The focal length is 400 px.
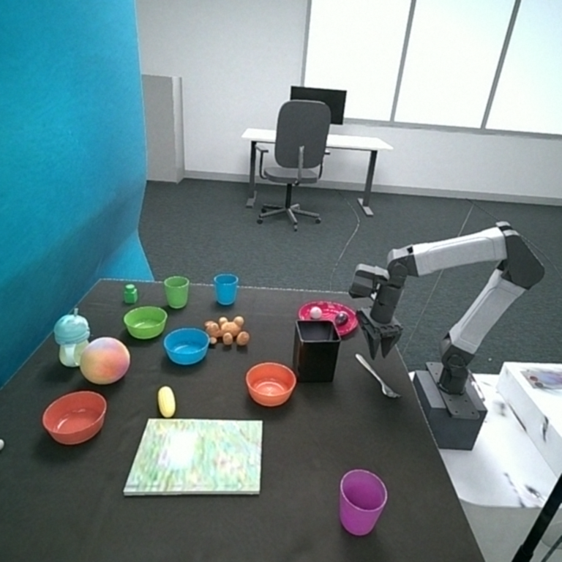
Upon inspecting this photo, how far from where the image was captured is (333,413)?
36.72 inches

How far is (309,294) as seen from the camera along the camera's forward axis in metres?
1.45

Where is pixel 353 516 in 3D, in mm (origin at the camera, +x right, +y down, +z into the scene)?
(118, 383, 651)

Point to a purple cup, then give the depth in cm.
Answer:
(364, 503), 71.8 cm

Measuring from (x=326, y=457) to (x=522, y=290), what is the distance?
1.787 feet

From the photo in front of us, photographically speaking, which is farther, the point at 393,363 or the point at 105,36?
the point at 105,36

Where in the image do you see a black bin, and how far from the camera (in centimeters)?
[309, 350], 97.0 centimeters

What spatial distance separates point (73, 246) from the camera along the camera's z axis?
1168 mm

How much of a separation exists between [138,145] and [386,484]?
149.2 cm

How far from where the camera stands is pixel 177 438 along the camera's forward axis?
82.6 cm

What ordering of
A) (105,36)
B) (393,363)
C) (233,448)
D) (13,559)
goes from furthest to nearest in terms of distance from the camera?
(105,36)
(393,363)
(233,448)
(13,559)

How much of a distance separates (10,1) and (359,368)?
1.14m

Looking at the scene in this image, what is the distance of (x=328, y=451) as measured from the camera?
2.745ft

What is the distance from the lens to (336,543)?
0.67 m

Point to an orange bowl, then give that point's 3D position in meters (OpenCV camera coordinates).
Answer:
(268, 381), at (-0.032, 0.253, 1.009)

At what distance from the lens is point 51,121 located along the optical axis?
38.55 inches

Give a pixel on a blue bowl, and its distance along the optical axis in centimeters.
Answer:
(189, 350), 110.0 centimeters

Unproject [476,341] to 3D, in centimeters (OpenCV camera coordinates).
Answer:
(45.8, 14.1, 93.9)

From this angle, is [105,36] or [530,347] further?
[530,347]

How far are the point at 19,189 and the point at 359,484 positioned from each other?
0.91 metres

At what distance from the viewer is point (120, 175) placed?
4.778 ft
